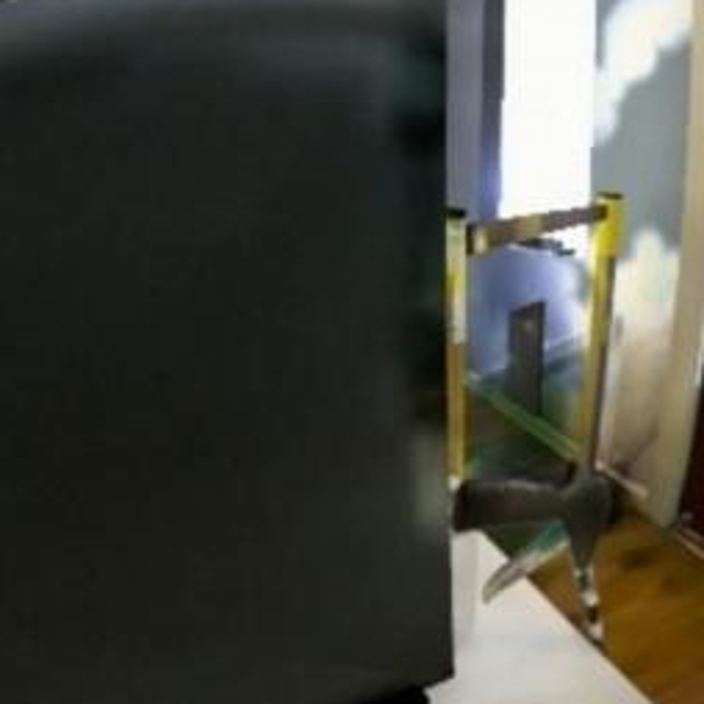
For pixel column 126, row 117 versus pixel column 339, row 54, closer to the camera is pixel column 126, row 117.
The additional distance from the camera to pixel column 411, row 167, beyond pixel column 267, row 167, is 0.059 m.
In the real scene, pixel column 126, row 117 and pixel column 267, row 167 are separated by 0.072 m, point to point.
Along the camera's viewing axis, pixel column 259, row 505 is 0.295 m out.
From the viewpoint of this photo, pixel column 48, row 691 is 0.268 m away.
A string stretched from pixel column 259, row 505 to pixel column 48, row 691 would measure 0.172 m.
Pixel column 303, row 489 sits 0.310 m from the camera.
